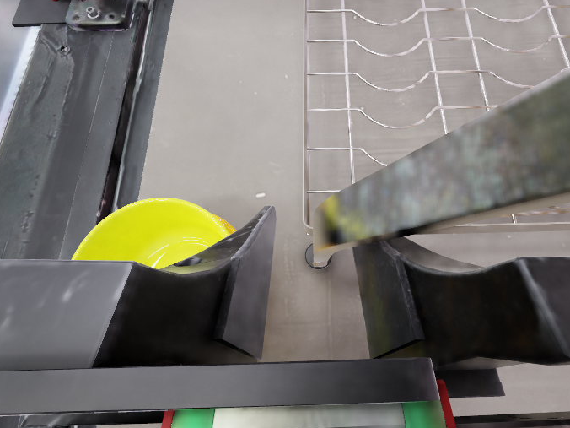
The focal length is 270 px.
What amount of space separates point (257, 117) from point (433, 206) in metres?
0.260

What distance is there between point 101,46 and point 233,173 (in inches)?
9.17

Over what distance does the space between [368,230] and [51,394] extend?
6.9cm

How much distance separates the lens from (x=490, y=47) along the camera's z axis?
27.3 centimetres

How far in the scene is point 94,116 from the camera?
31.3 cm

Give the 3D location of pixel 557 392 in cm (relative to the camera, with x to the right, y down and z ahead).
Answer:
(22.0, 14.2, 19.2)

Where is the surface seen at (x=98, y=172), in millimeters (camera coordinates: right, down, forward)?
(-180, -44, 295)

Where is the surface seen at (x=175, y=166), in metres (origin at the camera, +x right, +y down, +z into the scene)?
(-0.104, -0.050, 0.287)

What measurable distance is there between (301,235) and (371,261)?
15.0 centimetres

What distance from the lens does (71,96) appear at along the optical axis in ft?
1.058

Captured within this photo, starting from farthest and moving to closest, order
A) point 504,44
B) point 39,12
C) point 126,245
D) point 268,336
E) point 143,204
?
1. point 39,12
2. point 504,44
3. point 268,336
4. point 126,245
5. point 143,204

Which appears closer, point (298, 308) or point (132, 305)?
point (132, 305)

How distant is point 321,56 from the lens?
298mm

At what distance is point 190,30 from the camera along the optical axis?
1.085 feet

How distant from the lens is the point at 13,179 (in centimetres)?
30.2

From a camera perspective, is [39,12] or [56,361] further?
[39,12]

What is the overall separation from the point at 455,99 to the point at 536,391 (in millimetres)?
277

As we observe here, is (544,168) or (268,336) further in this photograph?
(268,336)

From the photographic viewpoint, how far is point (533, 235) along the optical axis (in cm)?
22.0

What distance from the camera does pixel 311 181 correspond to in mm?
263

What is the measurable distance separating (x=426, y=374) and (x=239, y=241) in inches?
3.04

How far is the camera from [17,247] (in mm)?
284

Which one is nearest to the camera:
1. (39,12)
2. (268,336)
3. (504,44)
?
(268,336)
